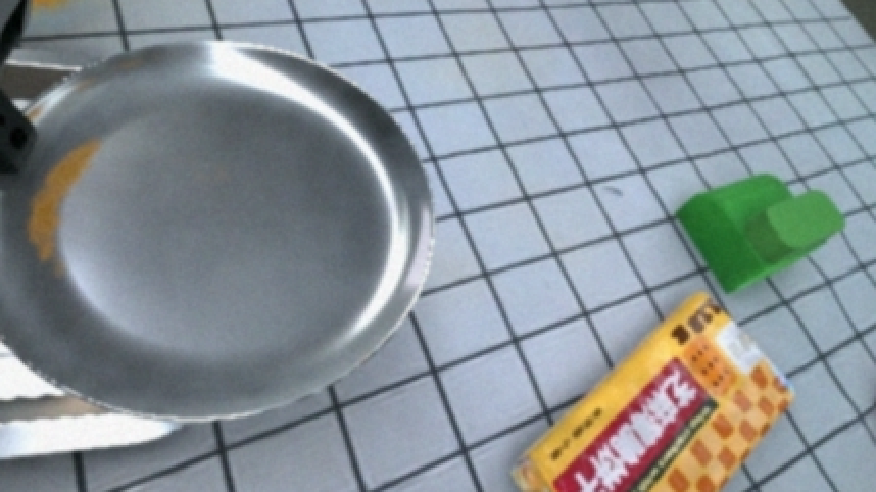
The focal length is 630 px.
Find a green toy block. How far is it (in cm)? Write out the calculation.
Location: (785, 229)
Edges: (737, 181), (791, 265)
Apparent span = √((791 - 737)² + (265 - 181)²) = 100 px
Actual span ≈ 6.1 cm
Depth = focal length · actual span / apparent span = 630 · 6.1 / 100 = 38.4 cm
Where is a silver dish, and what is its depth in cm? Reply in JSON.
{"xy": [229, 186], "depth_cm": 22.5}
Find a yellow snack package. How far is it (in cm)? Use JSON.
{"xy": [658, 423], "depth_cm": 30.6}
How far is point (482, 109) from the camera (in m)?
0.410
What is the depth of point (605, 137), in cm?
43.6
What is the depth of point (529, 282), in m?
0.352
